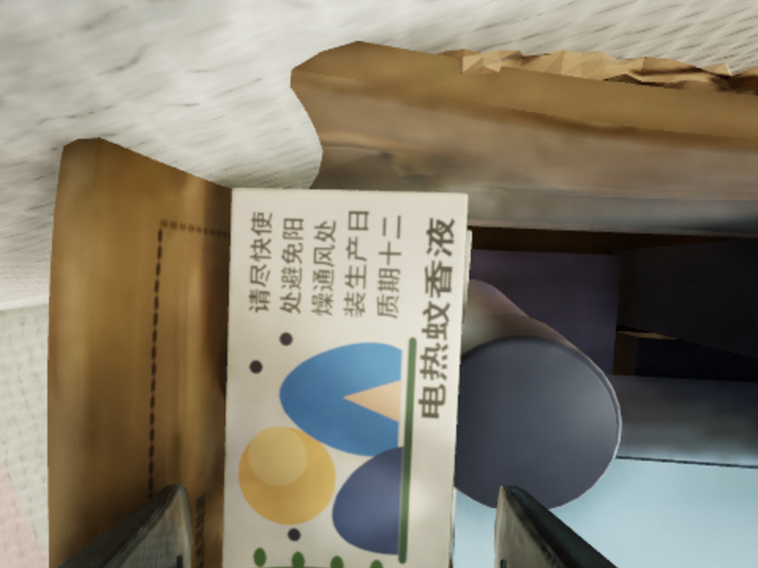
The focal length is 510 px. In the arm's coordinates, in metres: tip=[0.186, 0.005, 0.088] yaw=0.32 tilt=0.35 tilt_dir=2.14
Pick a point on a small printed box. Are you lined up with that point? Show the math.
Small printed box: pixel (382, 366)
Going straight down, the gripper lands at: (341, 499)
Error right in the image ≈ 0.008 m
Error up in the image ≈ 0.028 m
Image right, in the arm's axes = (cos(yaw), sin(yaw)) = (cos(0.32), sin(0.32)) = (0.949, 0.315)
Image up, in the arm's axes = (-sin(yaw), cos(yaw)) = (-0.315, 0.949)
Move = error right × image right + error up × image up = 0.008 × (0.949, 0.315) + 0.028 × (-0.315, 0.949) = (-0.001, 0.029) m
Goal = tip + move = (0.186, 0.005) + (-0.001, 0.029) = (0.185, 0.034) m
Length of the move = √((-0.001)² + 0.029²) = 0.029 m
Lined up (within 0.02 m)? 0.029 ≥ 0.02, so no
